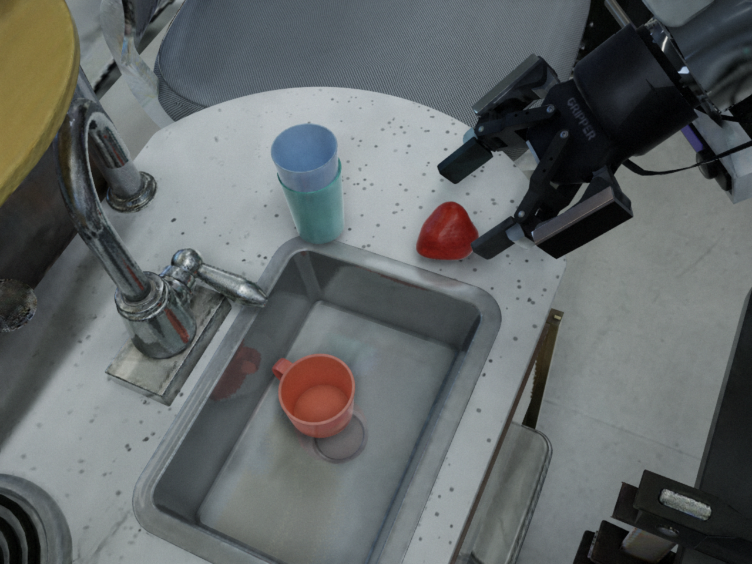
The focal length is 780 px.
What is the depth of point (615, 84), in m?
0.473
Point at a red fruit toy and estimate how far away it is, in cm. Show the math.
Location: (442, 234)
Edge pixels: (437, 259), (462, 206)
Apparent size = sqrt((462 - 437)**2 + (259 - 206)**2) = 59 px
Actual size ~ 4.4 cm
Distance = focal length * actual size / apparent size = 780 * 4.4 / 59 = 58.2 cm
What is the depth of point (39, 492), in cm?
52.3
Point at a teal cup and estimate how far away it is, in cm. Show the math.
Location: (324, 206)
Edge pixels: (290, 210), (342, 197)
Apparent size = sqrt((342 - 290)**2 + (210 - 197)**2) = 54 px
Actual size ~ 4.1 cm
Distance = focal length * actual size / apparent size = 780 * 4.1 / 54 = 59.2 cm
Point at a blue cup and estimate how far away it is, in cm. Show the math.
Location: (314, 148)
Edge pixels: (304, 123), (304, 192)
Apparent size = 192 - 123 = 69 px
Actual size ~ 5.2 cm
Distance = focal length * actual size / apparent size = 780 * 5.2 / 69 = 58.8 cm
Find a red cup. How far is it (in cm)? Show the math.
Location: (328, 386)
Edge pixels: (310, 354), (320, 437)
Apparent size = sqrt((320 - 310)**2 + (437 - 354)**2) = 84 px
Actual size ~ 6.4 cm
Distance = focal length * actual size / apparent size = 780 * 6.4 / 84 = 59.4 cm
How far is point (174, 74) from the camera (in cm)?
88.7
